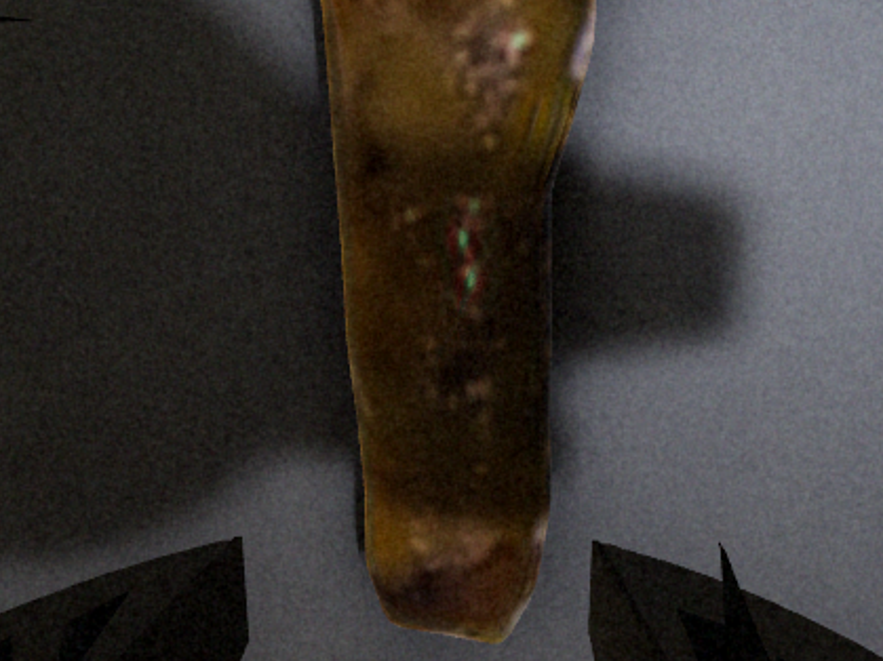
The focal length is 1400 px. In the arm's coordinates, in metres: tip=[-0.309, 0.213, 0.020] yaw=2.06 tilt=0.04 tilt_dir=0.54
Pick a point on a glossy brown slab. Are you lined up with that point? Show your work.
Glossy brown slab: pixel (441, 7)
Spot straight below the gripper: (424, 504)
Error right in the picture ≈ 0.003 m
Error up in the picture ≈ 0.056 m
Picture right, in the arm's axes = (cos(yaw), sin(yaw)) = (cos(2.06), sin(2.06)) = (-0.470, 0.883)
Picture up, in the arm's axes = (-sin(yaw), cos(yaw)) = (-0.883, -0.470)
Move = error right × picture right + error up × picture up = 0.003 × (-0.470, 0.883) + 0.056 × (-0.883, -0.470) = (-0.051, -0.024) m
Target = tip + move = (-0.309, 0.213) + (-0.051, -0.024) = (-0.360, 0.189) m
Distance to move = √((-0.051)² + (-0.024)²) = 0.056 m
Lined up (within 0.02 m)? 0.056 ≥ 0.02, so no
